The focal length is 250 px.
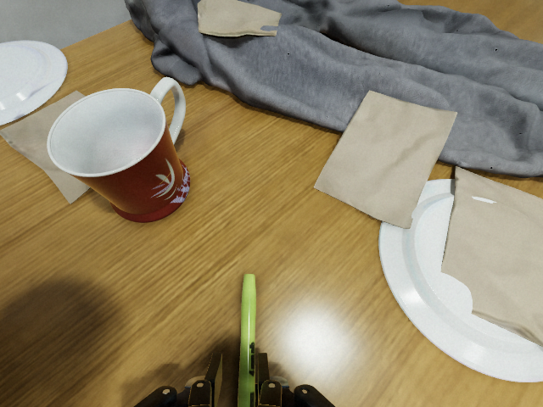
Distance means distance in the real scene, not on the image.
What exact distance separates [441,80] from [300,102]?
0.621 ft

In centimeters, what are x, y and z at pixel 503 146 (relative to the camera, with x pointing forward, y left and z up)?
(31.0, -26.9, 6.7)

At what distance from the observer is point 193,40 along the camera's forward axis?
313 millimetres

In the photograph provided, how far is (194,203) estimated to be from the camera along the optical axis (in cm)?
26.3

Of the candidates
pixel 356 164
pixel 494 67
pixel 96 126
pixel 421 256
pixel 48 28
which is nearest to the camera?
pixel 96 126

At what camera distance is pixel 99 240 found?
23.8 cm

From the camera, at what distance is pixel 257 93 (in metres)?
0.304

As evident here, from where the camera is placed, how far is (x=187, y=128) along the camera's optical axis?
308 millimetres

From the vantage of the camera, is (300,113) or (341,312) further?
(300,113)

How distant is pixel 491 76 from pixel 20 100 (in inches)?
24.69

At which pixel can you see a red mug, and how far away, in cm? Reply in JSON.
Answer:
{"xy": [128, 132], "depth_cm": 24.1}

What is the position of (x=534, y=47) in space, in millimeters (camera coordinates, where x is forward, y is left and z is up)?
(348, -339, 202)

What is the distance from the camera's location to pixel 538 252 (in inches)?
9.80

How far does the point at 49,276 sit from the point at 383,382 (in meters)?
0.313

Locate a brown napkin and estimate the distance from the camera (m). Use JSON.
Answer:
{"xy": [504, 265], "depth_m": 0.242}

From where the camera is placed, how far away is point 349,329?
22.1cm

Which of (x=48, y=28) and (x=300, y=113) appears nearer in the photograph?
(x=300, y=113)

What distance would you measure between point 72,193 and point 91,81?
0.188 metres

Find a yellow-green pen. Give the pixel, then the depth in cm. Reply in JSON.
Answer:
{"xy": [247, 390], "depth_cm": 18.5}

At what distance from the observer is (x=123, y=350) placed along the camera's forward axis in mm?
199
